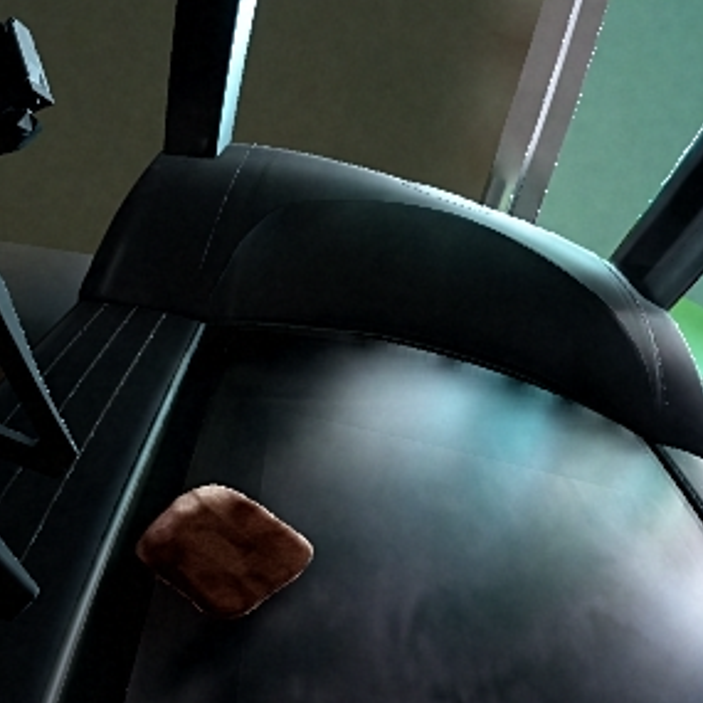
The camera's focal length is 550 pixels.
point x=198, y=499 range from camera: 0.345 metres
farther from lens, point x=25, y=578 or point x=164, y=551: point x=164, y=551
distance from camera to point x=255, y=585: 0.301 metres
